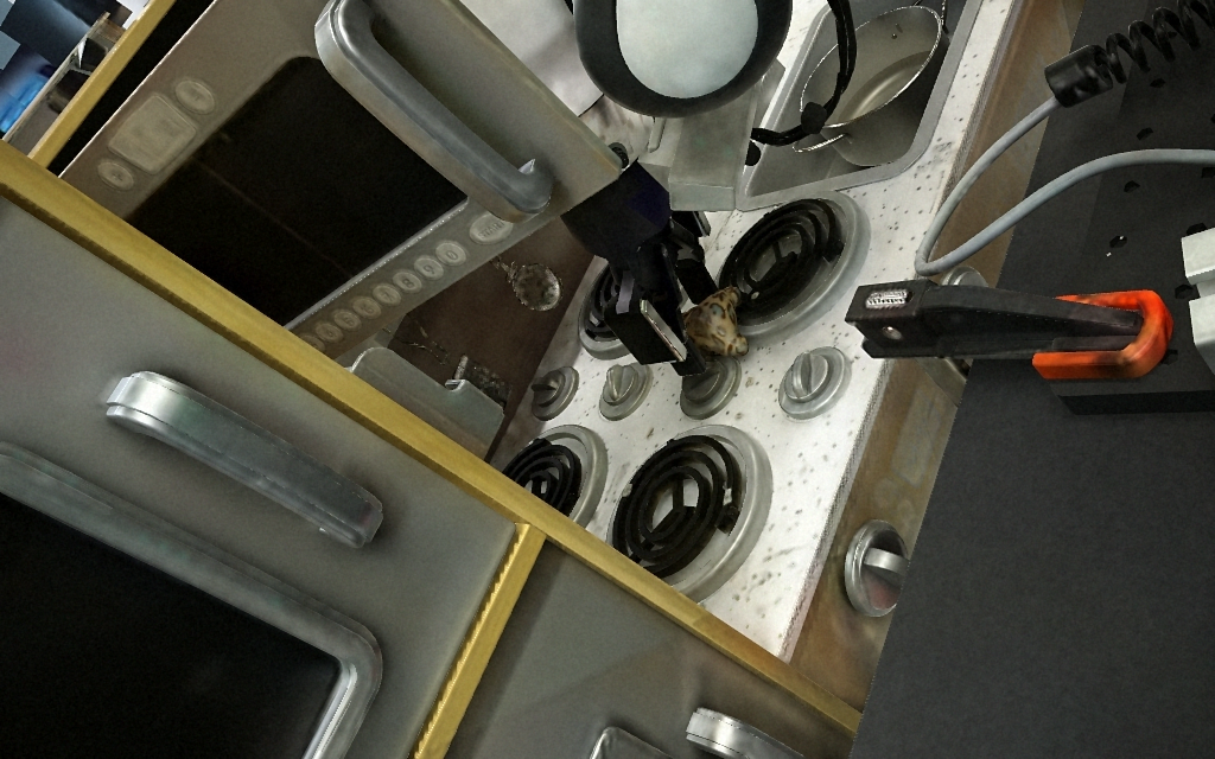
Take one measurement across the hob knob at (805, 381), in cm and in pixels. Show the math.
True span ~ 3.6 cm
Edge pixels: (795, 402), (820, 354)
Apparent span = sqrt((820 - 795)**2 + (402 - 354)**2) = 54 px
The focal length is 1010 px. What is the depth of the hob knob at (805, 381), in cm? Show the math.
Distance = focal length * true span / apparent span = 1010 * 3.6 / 54 = 67.3 cm
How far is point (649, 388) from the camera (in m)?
0.779
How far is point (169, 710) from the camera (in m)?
0.356
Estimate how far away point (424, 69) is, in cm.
39.9
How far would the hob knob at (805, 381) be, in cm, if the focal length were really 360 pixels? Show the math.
Distance = focal length * true span / apparent span = 360 * 3.6 / 54 = 24.0 cm
